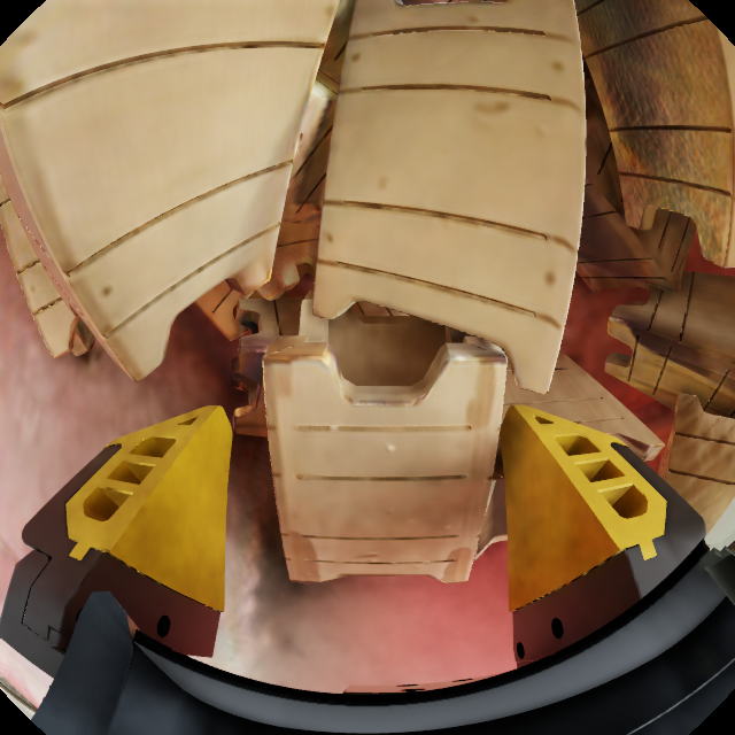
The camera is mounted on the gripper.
whats the distance gripper tips -> the point at (532, 233)
Measure in cm. -> 6.9
aim check on the point at (263, 146), tolerance 4.1 centimeters
Answer yes or no. -> No.
Gripper pointing at the point at (441, 123) with under 4 centimeters of offset from its axis? Answer yes or no. -> No.
How far to go forward till I'm level with the point at (441, 123)? Measure in cm. -> 2.4
